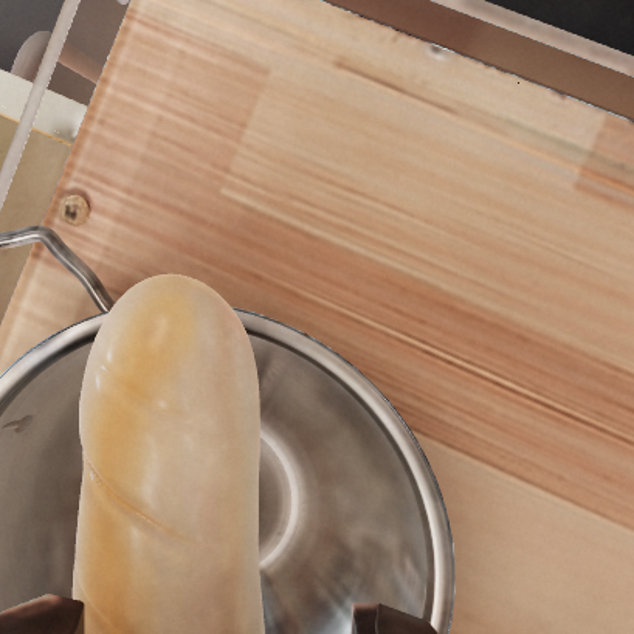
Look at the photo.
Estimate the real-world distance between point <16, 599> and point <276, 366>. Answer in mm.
73 millimetres

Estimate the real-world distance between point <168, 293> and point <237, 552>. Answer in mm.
41 millimetres

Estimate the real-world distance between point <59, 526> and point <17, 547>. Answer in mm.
10 millimetres

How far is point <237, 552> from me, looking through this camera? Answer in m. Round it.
0.11 metres

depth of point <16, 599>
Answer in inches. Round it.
6 inches

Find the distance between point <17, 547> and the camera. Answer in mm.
142 millimetres

